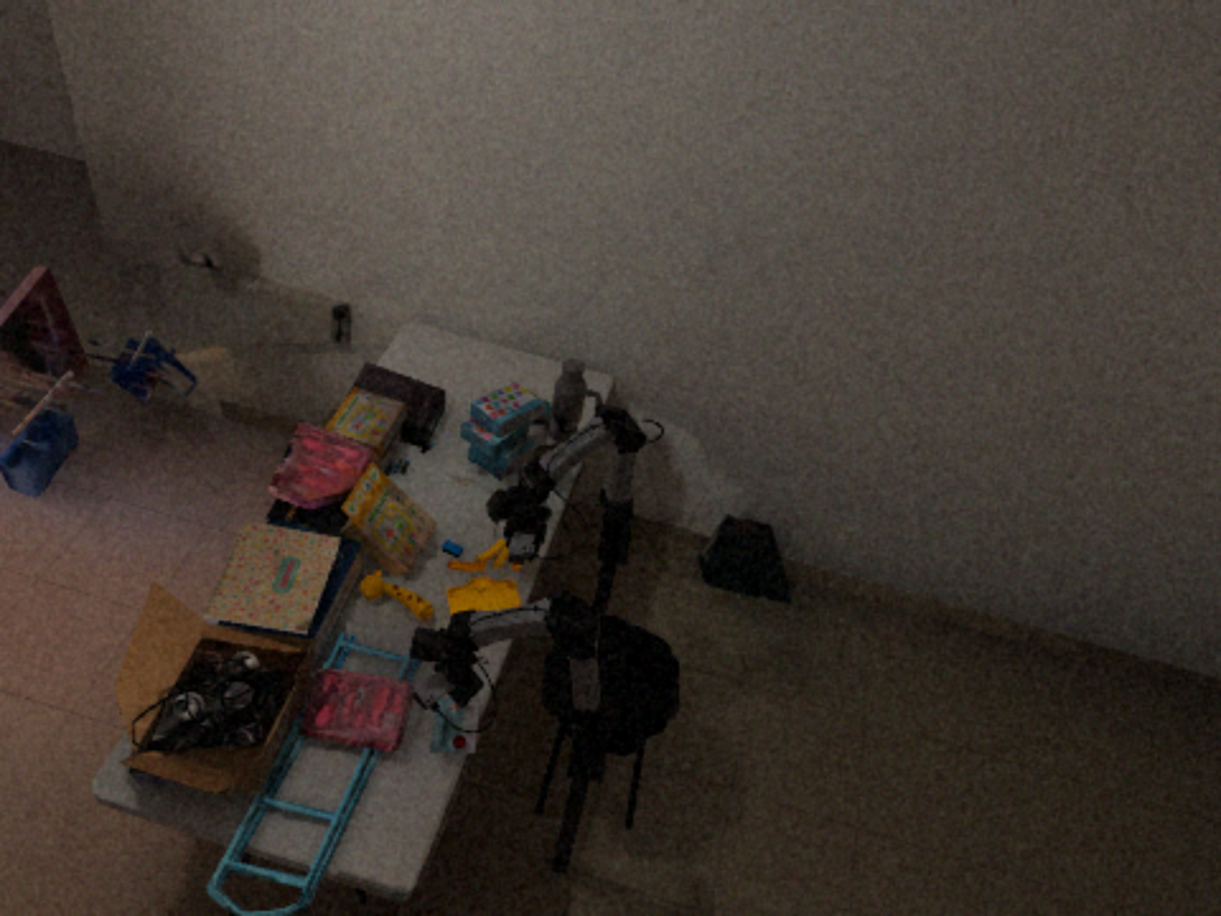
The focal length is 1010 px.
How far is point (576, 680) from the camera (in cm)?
208.2
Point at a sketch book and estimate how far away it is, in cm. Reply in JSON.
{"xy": [263, 596], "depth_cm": 228.8}
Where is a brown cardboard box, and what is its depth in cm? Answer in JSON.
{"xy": [156, 655], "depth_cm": 207.4}
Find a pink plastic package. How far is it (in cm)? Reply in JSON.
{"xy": [319, 461], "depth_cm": 257.1}
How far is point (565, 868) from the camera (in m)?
2.71
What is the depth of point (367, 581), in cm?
242.8
